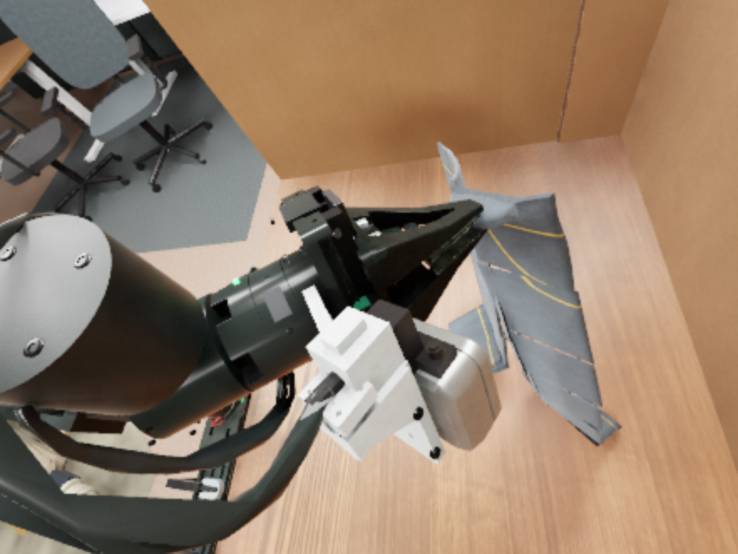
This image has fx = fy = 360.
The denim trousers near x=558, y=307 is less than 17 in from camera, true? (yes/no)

Yes

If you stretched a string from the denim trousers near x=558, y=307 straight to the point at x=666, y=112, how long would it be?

19.9 in

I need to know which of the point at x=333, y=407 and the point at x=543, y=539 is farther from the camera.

The point at x=543, y=539

